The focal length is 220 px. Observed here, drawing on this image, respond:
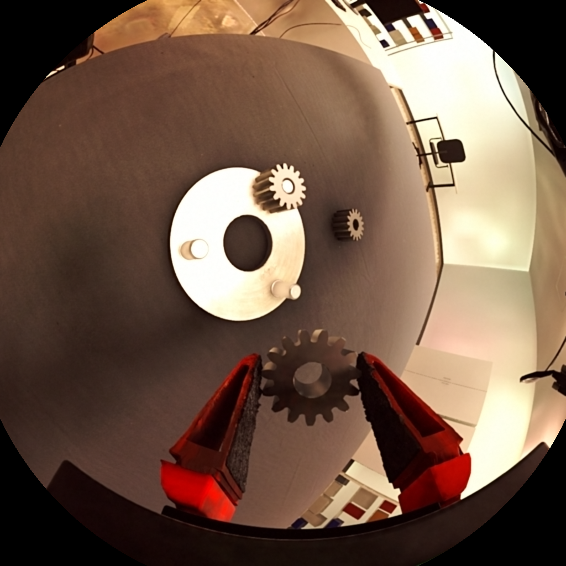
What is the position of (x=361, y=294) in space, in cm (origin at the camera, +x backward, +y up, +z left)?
(-33.3, -1.9, -12.6)

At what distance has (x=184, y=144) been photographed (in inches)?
5.56

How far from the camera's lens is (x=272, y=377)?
8.1 cm

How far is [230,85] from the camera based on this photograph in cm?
15.3

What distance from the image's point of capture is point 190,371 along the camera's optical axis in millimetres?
167

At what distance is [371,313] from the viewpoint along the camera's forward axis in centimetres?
36.6

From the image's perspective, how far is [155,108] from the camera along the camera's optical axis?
0.116 metres

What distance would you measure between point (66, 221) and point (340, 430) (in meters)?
0.515

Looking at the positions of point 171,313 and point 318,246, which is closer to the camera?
point 171,313

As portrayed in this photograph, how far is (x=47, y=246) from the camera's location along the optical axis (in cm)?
8.4

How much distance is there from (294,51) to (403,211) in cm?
41.7

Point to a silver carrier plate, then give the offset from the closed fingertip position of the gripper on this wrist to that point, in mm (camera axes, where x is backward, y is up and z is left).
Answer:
(213, 283), offset (-73, 41, 68)

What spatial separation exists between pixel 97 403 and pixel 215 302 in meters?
0.140

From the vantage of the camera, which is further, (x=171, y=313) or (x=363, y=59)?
(x=363, y=59)

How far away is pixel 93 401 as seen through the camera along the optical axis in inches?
4.26

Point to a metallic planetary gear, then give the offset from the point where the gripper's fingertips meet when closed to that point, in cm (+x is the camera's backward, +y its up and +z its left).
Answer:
[271,177], offset (-6.6, 12.7, 2.1)

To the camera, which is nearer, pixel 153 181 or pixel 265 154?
pixel 153 181

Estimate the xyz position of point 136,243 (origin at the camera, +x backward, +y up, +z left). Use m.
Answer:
(-0.131, 0.029, 0.107)

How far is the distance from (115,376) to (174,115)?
0.220 metres
